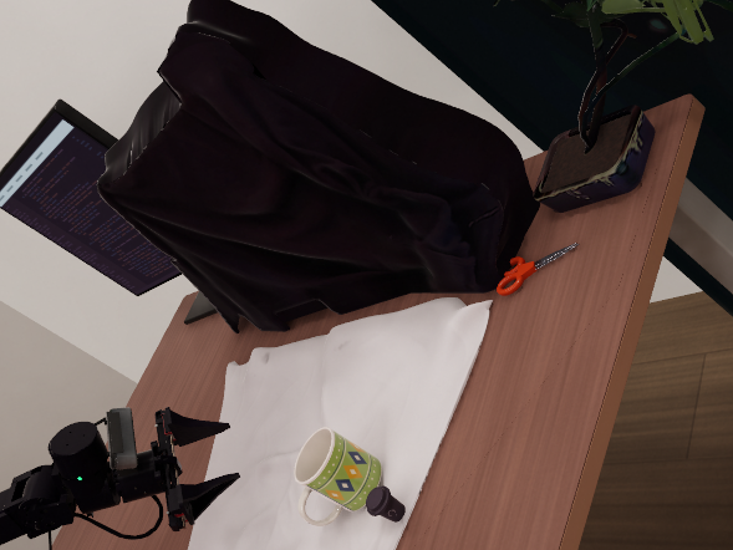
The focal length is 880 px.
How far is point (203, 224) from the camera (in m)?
1.457
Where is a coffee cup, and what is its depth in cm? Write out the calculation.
Pixel: (335, 462)
Opposite edges: (305, 521), (354, 443)
Size in pixels = √((354 - 305)² + (521 - 443)²) = 92 px
Physical size ≈ 11.4 cm
Depth = focal length · physical size / size in pixels = 880 · 11.4 / 92 = 109.0 cm
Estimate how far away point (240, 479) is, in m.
1.439
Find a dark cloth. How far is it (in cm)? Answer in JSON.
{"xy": [263, 227], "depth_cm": 139.3}
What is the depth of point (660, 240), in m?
0.978
